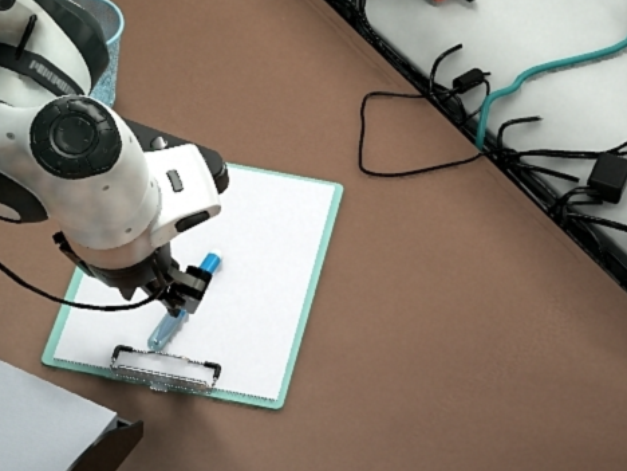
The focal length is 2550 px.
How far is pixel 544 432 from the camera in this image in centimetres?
231.8

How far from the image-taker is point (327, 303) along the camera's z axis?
2418 mm

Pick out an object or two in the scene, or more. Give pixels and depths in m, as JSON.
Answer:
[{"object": "desk cables", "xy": [608, 185], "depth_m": 2.545}]

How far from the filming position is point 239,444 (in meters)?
2.281

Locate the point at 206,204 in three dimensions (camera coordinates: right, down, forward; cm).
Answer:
(-8.8, -2.5, 211.0)

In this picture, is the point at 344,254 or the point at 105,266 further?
the point at 344,254

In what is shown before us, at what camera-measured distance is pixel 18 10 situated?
202.7cm

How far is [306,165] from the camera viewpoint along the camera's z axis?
2557mm

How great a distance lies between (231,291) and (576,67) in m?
0.521

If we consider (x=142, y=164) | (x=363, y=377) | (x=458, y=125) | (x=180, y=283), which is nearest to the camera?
(x=142, y=164)

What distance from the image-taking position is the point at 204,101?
2617mm

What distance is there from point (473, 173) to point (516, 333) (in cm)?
22.3

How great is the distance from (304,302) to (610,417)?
30.8 centimetres

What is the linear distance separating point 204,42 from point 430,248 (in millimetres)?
375

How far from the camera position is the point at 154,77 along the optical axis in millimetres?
2639

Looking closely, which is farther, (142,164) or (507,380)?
(507,380)

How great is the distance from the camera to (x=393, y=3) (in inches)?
109.01

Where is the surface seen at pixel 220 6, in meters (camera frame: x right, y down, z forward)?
(-0.100, -0.245, 2.731)
